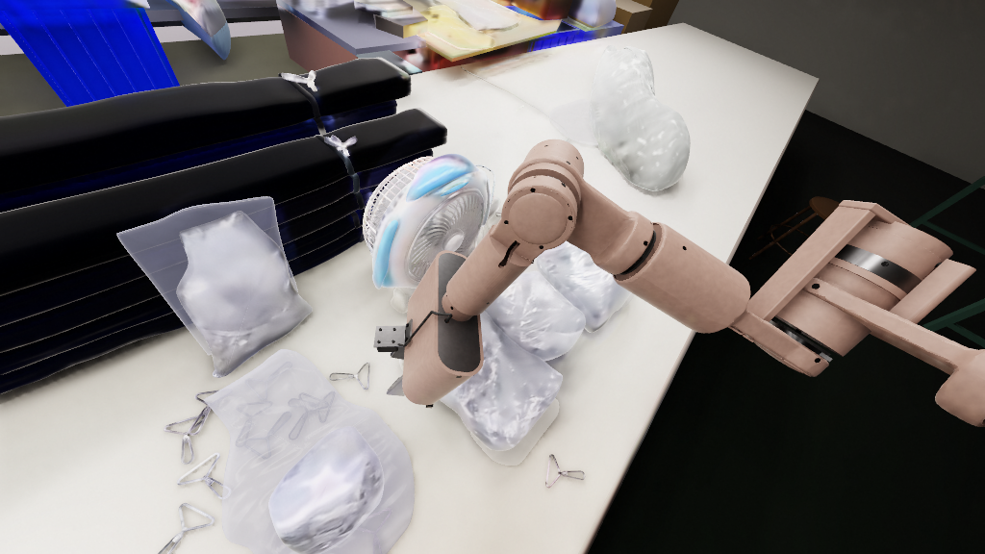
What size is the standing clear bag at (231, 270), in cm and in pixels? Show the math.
Real span: about 23.8 cm
Edges: (188, 207), (278, 339)
Apparent span = sqrt((278 - 188)^2 + (339 - 207)^2) = 160 px
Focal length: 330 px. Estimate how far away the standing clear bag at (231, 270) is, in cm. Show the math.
Distance from the camera = focal length * real span / apparent span = 330 * 23.8 / 160 = 49.1 cm
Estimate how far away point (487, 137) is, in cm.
114.5
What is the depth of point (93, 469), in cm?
42.4
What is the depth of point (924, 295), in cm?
25.7
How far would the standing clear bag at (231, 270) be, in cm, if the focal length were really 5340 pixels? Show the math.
Distance from the camera = focal length * real span / apparent span = 5340 * 23.8 / 160 = 794.3 cm
